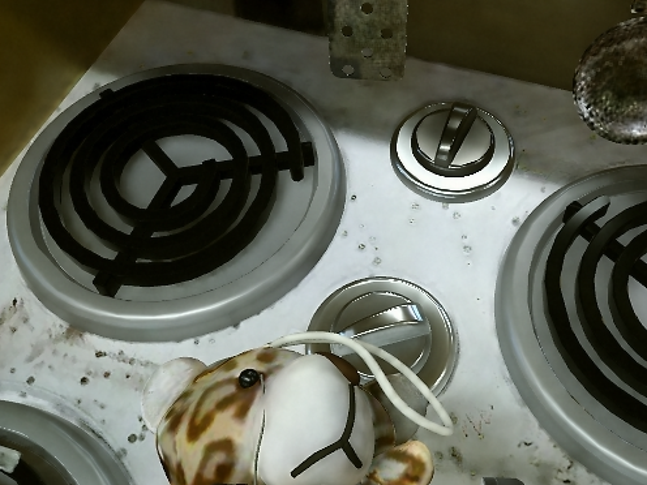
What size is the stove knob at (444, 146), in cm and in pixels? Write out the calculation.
True size ≈ 3.5 cm
Edges: (417, 160), (488, 125)
Apparent size = √((488 - 417)² + (160 - 125)²) = 79 px
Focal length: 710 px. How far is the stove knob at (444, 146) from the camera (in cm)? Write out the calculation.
Distance = focal length · true size / apparent size = 710 · 3.5 / 79 = 31.5 cm
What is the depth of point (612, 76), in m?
0.237
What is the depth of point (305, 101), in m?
0.309
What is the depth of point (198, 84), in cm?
30.7
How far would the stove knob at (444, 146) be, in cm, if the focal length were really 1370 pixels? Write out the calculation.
Distance = focal length · true size / apparent size = 1370 · 3.5 / 79 = 60.7 cm
